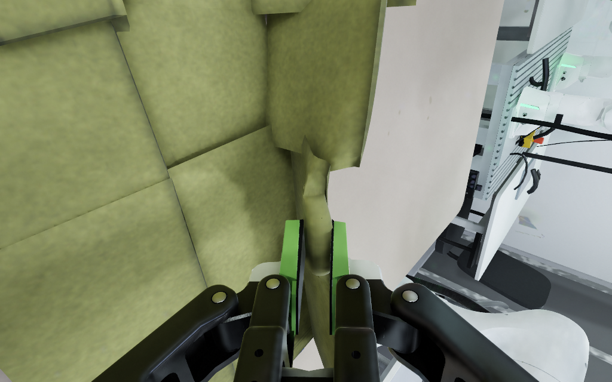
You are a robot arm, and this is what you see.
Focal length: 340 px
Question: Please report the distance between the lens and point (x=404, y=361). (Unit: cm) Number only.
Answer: 11.6

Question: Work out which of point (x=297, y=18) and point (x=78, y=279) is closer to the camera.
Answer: point (x=78, y=279)

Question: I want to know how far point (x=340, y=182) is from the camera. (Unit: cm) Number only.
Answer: 31.6

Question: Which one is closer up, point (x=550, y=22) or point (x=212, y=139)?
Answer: point (x=212, y=139)

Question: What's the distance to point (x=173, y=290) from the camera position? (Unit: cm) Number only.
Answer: 17.5

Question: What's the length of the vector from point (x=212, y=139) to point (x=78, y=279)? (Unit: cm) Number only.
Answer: 8.8

